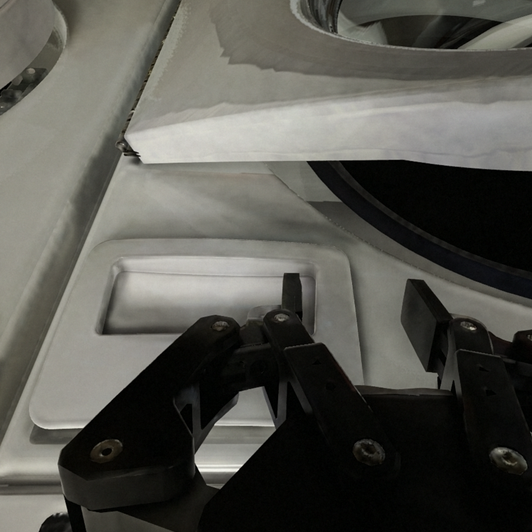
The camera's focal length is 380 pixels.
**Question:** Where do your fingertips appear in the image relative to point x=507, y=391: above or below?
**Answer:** Above.

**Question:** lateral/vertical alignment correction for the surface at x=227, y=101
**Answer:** 6.0 cm to the left, 8.2 cm up.

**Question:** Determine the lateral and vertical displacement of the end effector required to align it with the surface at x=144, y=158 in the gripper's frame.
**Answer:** 12.3 cm to the left, 4.9 cm up.

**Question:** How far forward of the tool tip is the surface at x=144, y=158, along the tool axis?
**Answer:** About 10.1 cm.

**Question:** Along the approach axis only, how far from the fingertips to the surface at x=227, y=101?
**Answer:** About 6.1 cm.

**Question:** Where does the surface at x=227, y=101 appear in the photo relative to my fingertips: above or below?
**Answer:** Above.

